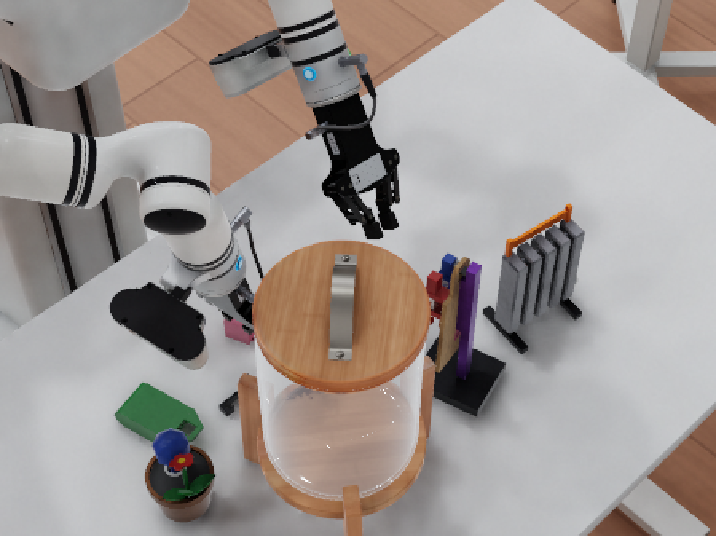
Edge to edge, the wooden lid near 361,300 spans 0.15 m.
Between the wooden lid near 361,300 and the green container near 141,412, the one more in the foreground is the wooden lid.
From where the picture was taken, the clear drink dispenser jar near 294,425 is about 1.26 m away.
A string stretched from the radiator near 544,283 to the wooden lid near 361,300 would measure 0.37 m.
